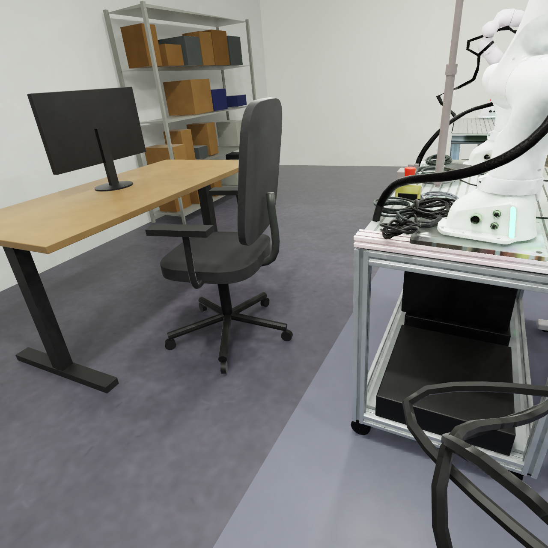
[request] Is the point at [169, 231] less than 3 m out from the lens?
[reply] Yep.
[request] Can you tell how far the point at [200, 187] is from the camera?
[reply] Roughly 2.04 m from the viewpoint.
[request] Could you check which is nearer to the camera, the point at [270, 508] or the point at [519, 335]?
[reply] Closer: the point at [270, 508]
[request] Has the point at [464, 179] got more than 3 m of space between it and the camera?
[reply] Nope.
